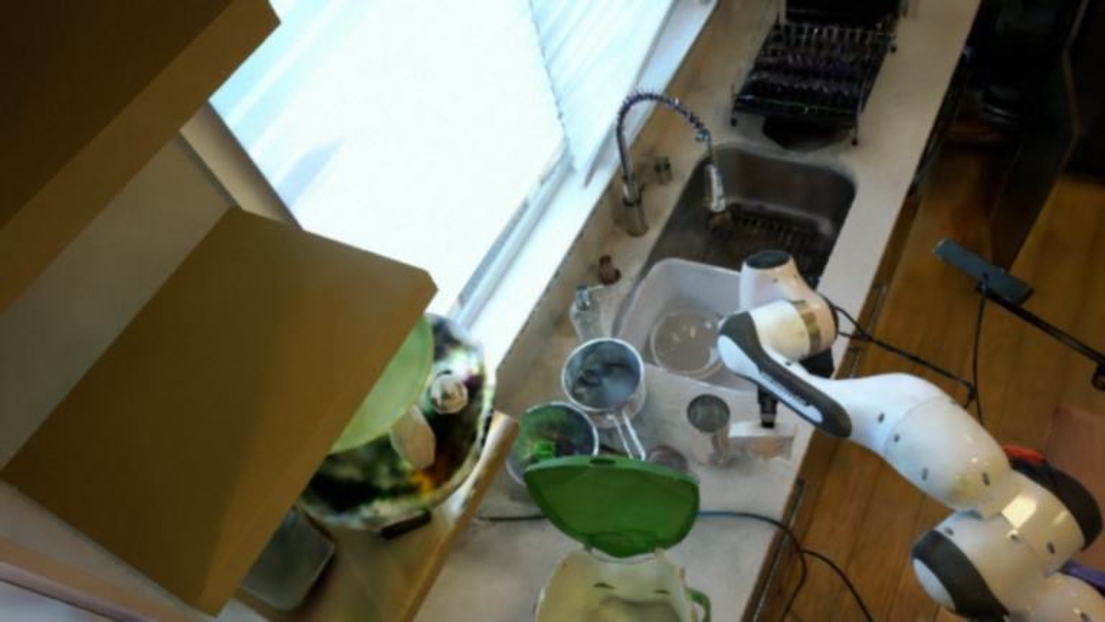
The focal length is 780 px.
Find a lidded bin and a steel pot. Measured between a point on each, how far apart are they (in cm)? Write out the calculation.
Lidded bin: at (596, 514), depth ~ 126.8 cm
Steel pot: at (607, 382), depth ~ 172.2 cm
Offset across the image ~ 18.1 cm
Depth offset = 172.2 - 126.8 = 45.4 cm
Straight-line distance = sqrt(offset across the image**2 + depth offset**2) = sqrt(18.1**2 + 45.4**2) = 48.9 cm
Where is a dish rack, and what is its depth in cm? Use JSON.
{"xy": [803, 105], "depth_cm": 193.0}
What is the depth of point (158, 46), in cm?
54.1
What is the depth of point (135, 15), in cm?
57.4
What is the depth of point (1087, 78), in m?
2.438
